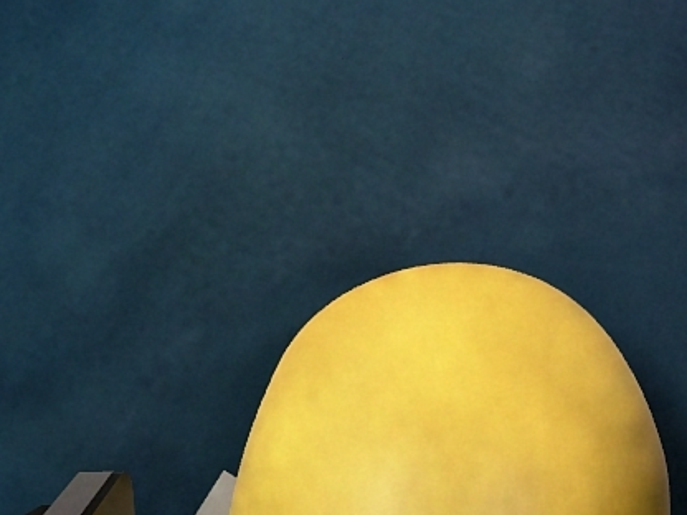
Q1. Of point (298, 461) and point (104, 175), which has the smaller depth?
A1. point (298, 461)

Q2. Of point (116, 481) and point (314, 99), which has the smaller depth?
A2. point (116, 481)

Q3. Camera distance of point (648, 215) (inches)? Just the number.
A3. 8.2

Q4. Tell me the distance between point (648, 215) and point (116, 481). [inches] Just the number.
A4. 5.1

